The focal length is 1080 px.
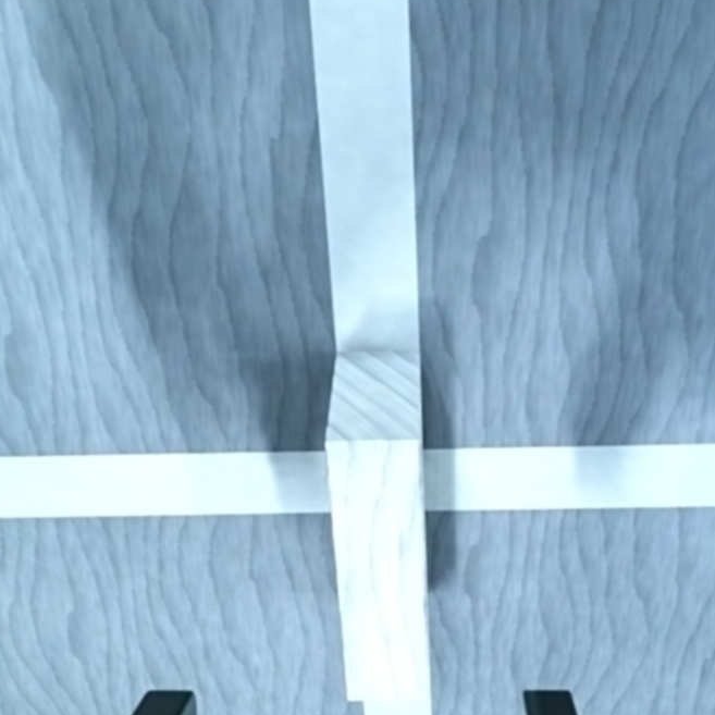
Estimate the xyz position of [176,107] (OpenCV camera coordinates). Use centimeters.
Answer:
(-2.7, -3.8, 16.2)

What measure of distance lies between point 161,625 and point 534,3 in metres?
0.14

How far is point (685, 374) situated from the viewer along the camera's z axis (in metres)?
0.18

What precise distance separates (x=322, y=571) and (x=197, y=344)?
5.5 cm

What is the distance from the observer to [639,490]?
0.20m

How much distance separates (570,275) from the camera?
17.4cm

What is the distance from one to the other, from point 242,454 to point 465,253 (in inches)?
2.21

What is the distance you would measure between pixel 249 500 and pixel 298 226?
0.06 meters

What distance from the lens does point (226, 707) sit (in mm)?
231

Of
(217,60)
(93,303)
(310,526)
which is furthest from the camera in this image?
(310,526)

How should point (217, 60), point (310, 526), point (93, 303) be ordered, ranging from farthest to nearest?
1. point (310, 526)
2. point (93, 303)
3. point (217, 60)

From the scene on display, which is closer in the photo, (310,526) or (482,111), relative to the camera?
(482,111)

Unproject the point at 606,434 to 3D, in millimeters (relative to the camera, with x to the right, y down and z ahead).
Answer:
(44, 14, 190)

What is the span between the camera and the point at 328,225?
17.1 centimetres

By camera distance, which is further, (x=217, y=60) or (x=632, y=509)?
(x=632, y=509)

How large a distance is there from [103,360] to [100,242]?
0.02 m

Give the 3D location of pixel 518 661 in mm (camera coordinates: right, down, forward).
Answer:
(33, 62, 220)

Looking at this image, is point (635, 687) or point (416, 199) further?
point (635, 687)

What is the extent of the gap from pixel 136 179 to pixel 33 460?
61 millimetres

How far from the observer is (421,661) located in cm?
18.5

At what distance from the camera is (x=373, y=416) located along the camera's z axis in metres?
0.17

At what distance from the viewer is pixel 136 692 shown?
0.23 metres

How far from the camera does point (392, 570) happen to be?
174 millimetres
